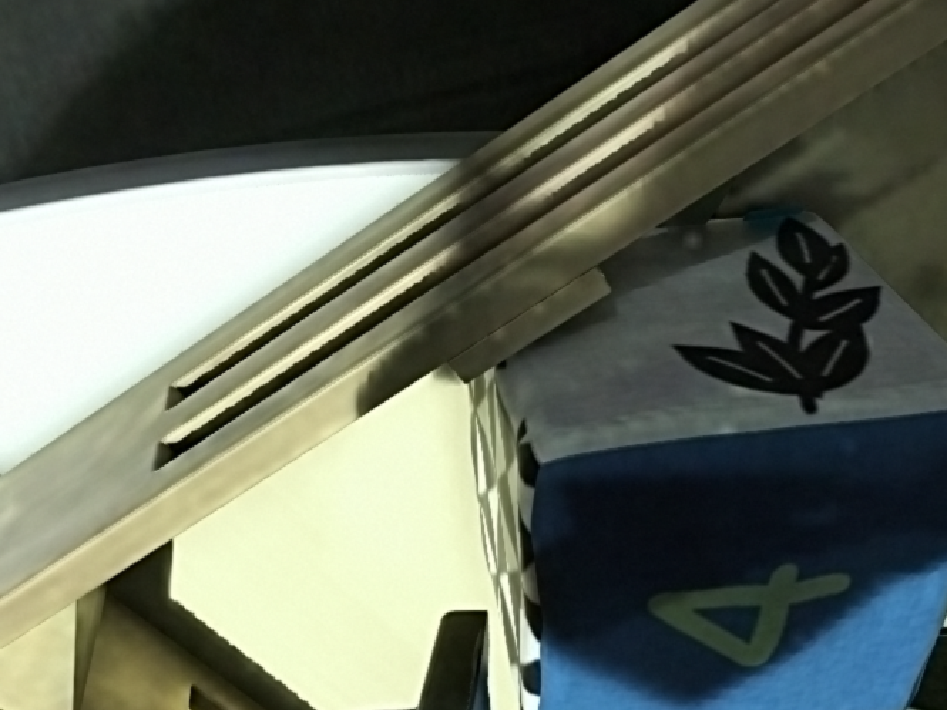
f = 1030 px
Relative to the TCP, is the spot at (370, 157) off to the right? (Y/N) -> N
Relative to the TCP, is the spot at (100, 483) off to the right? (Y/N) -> N
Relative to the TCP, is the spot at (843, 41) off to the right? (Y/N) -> Y
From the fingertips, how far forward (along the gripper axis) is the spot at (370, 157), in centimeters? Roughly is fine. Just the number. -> 6
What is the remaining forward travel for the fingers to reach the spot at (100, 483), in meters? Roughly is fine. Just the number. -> 0.03
